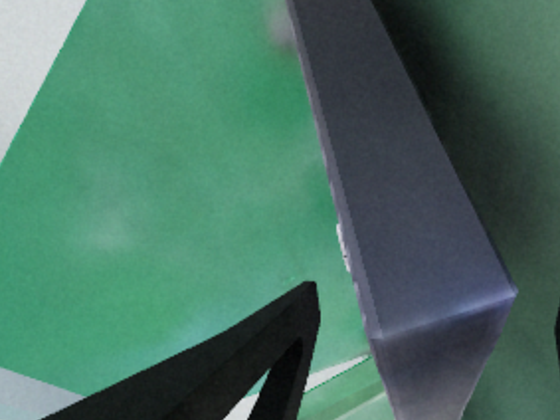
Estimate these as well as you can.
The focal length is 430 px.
The tray at column 424, row 304 is at a depth of 7.7 centimetres.
The surface at column 343, row 179 is at a depth of 10.0 centimetres.
The surface at column 371, row 82 is at a depth of 11.9 centimetres.
